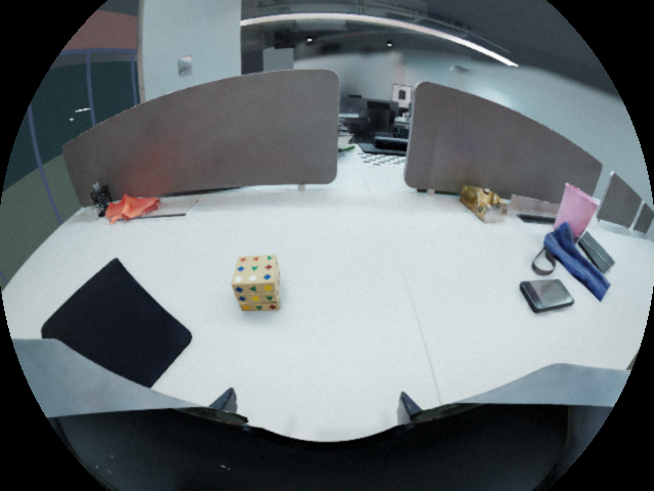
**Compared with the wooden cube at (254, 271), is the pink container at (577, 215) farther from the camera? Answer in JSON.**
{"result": true}

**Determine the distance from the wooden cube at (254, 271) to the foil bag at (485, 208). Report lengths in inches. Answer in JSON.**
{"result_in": 23.8}

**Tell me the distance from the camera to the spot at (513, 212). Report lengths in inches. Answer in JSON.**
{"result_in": 23.8}

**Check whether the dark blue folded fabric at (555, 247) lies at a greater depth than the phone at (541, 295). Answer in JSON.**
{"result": true}

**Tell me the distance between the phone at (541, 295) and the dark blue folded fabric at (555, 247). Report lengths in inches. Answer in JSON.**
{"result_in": 11.1}

